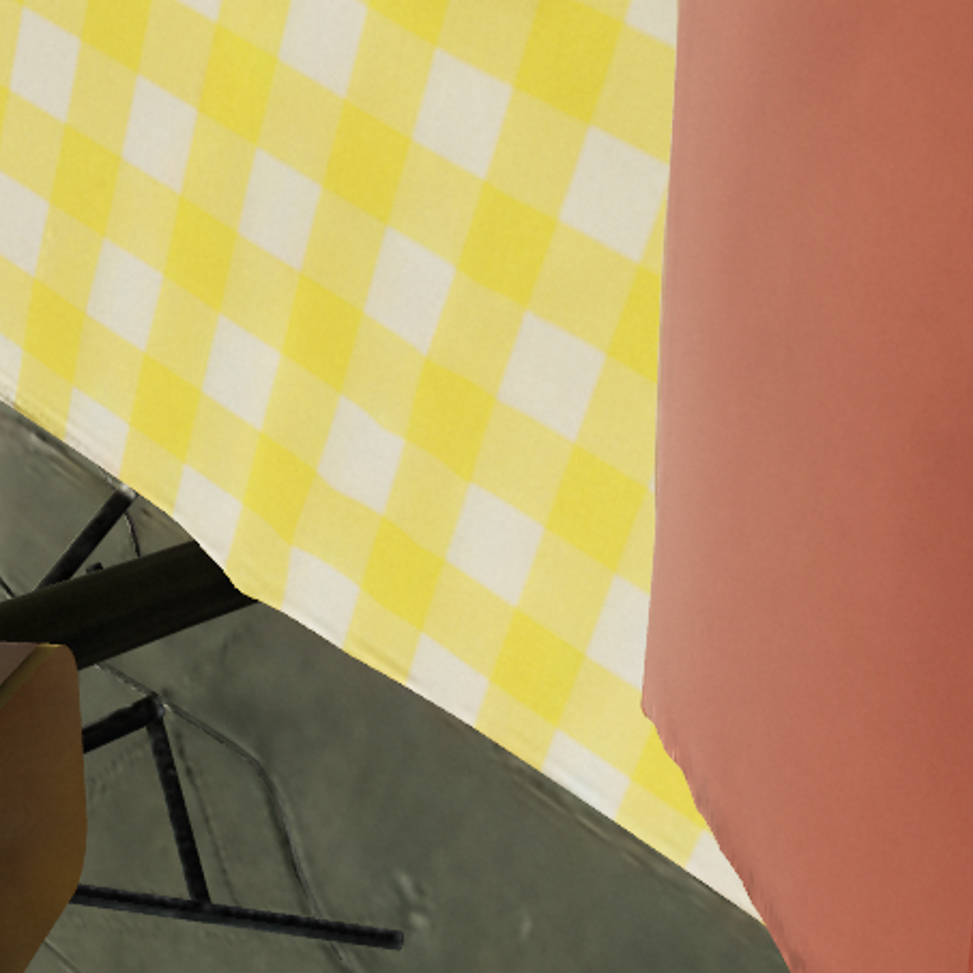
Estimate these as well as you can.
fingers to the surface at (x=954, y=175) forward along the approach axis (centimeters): 2.2
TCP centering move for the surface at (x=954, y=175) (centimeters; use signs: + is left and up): (-3.1, +4.6)
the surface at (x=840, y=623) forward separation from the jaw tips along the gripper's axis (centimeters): 3.7
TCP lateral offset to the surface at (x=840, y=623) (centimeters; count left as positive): -2.4
